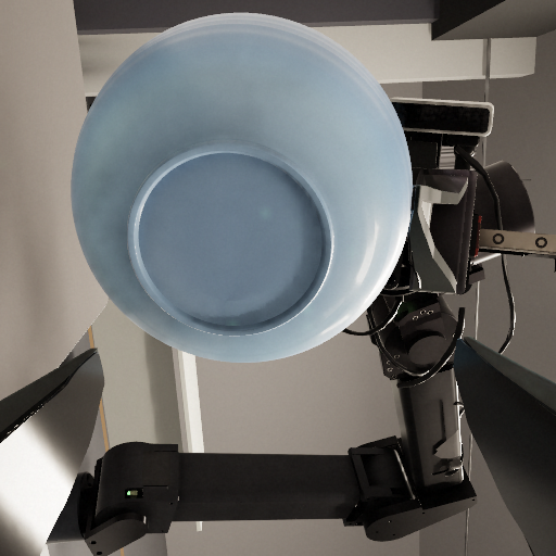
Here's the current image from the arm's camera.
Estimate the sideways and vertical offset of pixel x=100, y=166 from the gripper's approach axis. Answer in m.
left 0.06 m, up 0.04 m

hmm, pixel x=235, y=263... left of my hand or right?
left

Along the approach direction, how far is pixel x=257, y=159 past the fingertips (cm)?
approx. 4 cm

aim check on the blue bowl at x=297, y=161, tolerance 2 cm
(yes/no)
no

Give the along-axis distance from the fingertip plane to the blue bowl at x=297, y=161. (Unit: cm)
approx. 5 cm

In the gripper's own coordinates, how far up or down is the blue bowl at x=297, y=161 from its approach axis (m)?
up 0.04 m

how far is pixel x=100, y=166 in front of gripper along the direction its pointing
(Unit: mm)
approx. 55 mm

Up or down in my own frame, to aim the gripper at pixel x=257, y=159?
up

